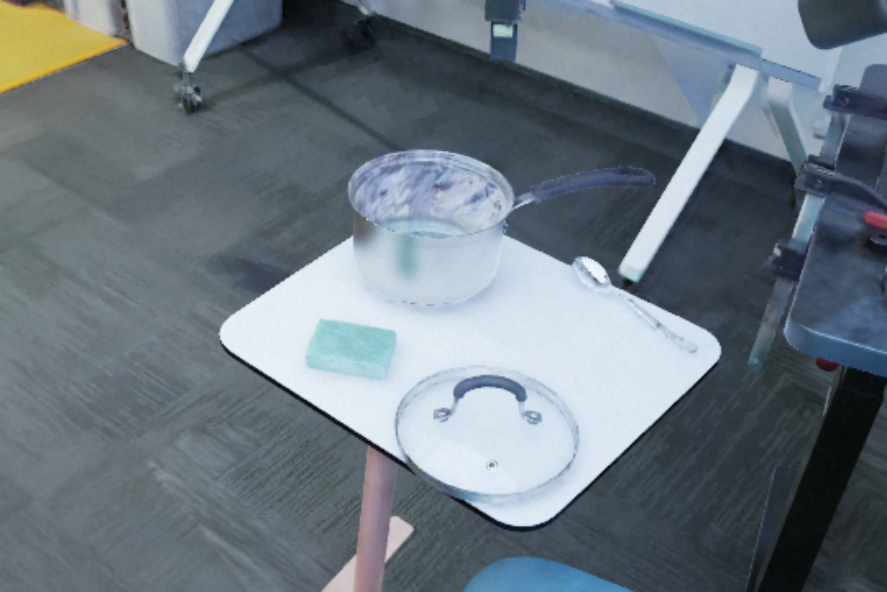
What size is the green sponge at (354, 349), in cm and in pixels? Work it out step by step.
Physical size ≈ 8.2 cm
Edge pixels: (310, 341), (392, 356)
Size in the image = √((392 - 310)² + (356 - 341)²) = 83 px
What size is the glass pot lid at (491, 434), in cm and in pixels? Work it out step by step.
Physical size ≈ 16.6 cm
Edge pixels: (395, 434), (579, 434)
Size in the image = 579 - 395 = 184 px
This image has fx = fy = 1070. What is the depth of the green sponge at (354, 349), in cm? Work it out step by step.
Depth = focal length × physical size / size in the image = 1070 × 8.2 / 83 = 105.7 cm
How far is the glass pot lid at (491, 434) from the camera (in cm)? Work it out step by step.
Depth = focal length × physical size / size in the image = 1070 × 16.6 / 184 = 96.5 cm
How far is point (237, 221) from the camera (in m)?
2.361
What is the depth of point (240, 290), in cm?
216.3
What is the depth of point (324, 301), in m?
1.133
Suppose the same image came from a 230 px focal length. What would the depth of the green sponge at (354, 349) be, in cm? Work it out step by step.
Depth = focal length × physical size / size in the image = 230 × 8.2 / 83 = 22.7 cm
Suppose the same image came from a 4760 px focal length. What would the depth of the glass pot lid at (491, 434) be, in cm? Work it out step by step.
Depth = focal length × physical size / size in the image = 4760 × 16.6 / 184 = 429.4 cm
